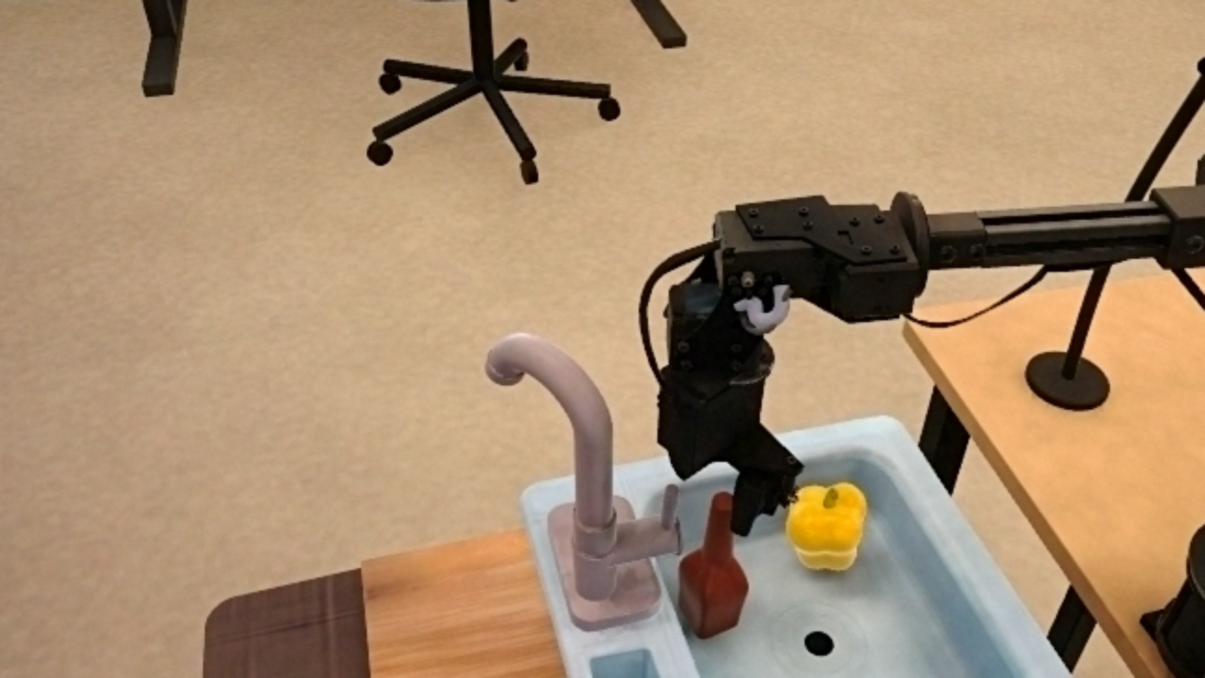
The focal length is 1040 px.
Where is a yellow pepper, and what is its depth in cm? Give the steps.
Location: (811, 526)
Edge pixels: (786, 521), (862, 528)
Size in the image = √((862 − 786)² + (528 − 521)²) = 76 px
Physical size ≈ 4.7 cm
Depth = focal length × physical size ÷ size in the image = 1040 × 4.7 ÷ 76 = 64.3 cm
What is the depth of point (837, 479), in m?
0.713
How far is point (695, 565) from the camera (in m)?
0.628
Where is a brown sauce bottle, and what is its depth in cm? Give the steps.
Location: (710, 585)
Edge pixels: (677, 566), (740, 566)
Size in the image = 740 − 677 = 63 px
Physical size ≈ 4.0 cm
Depth = focal length × physical size ÷ size in the image = 1040 × 4.0 ÷ 63 = 66.0 cm
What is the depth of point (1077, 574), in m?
0.776
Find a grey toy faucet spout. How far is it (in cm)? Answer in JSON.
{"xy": [507, 360], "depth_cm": 54.1}
